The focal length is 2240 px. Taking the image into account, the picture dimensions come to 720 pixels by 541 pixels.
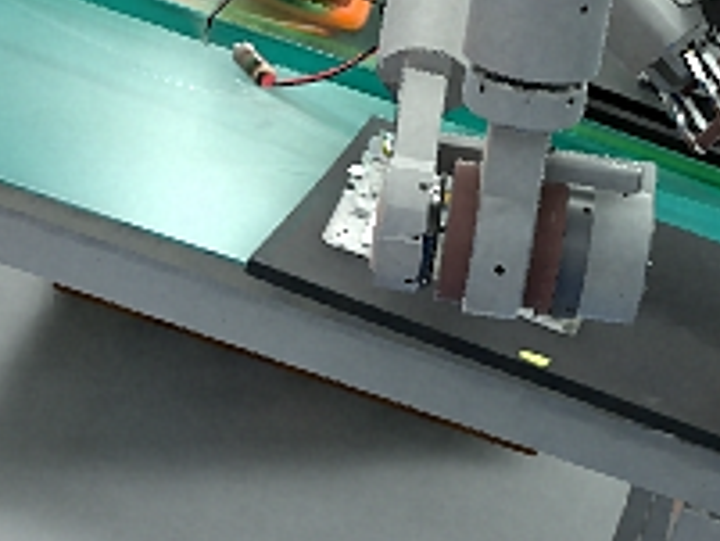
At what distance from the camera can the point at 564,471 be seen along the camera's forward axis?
2.591 metres

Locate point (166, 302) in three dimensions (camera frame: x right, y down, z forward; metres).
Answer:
(-0.115, 0.019, 1.349)

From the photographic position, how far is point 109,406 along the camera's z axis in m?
2.475

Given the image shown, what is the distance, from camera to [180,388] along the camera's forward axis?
254.3 cm

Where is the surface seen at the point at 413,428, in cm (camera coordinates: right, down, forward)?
(6.2, 18.2, 259.2)

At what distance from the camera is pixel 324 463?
248.0 cm

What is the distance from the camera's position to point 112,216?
1280mm

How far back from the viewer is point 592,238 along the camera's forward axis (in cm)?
107.0

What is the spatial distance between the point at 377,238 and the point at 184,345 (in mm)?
1565

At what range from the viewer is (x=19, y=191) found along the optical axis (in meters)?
1.310

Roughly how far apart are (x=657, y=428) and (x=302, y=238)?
9.14 inches

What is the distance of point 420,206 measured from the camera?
3.516ft

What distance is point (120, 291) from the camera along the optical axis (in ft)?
4.442

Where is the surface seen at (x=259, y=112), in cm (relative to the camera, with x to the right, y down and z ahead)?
(-6.4, -10.2, 145.4)
